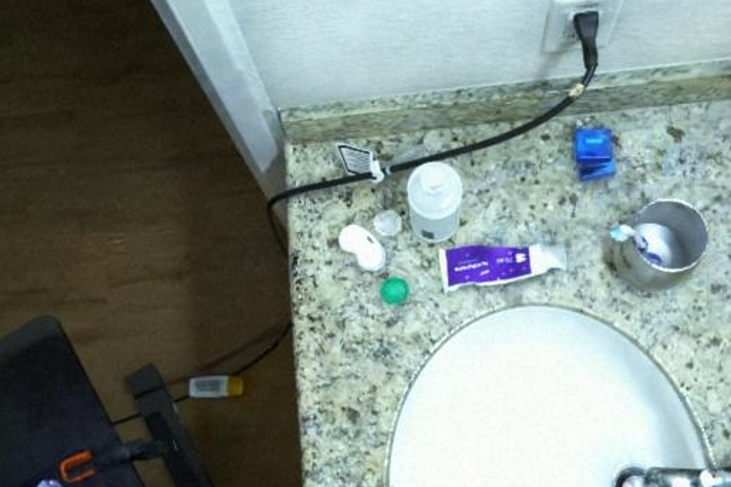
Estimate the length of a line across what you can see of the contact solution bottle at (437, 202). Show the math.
Physical size: about 5.5 cm
Opposite edges: (408, 202), (460, 202)
Size in the image = 460 - 408 = 52 px
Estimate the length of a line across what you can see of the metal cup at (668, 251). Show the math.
Physical size: about 8.3 cm
Opposite edges: (628, 221), (694, 270)
Size in the image = sqrt((694 - 628)^2 + (270 - 221)^2) = 82 px
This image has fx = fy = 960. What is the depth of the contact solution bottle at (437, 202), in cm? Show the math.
Distance = focal length * physical size / size in the image = 960 * 5.5 / 52 = 101.5 cm
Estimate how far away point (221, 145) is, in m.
2.081
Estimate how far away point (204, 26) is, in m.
0.895
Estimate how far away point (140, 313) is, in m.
2.002
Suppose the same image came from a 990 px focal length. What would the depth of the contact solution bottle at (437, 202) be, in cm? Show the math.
Distance = focal length * physical size / size in the image = 990 * 5.5 / 52 = 104.7 cm
